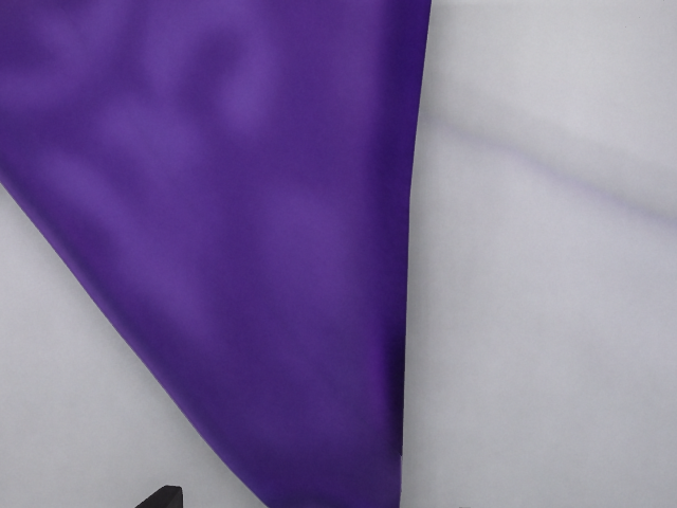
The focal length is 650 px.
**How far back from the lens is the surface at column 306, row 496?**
Looks like 13.1 centimetres.

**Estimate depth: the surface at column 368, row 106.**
Roughly 12.7 centimetres.

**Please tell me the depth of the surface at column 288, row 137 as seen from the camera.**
13.1 centimetres or so.

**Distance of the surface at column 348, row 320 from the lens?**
Around 12.9 centimetres.

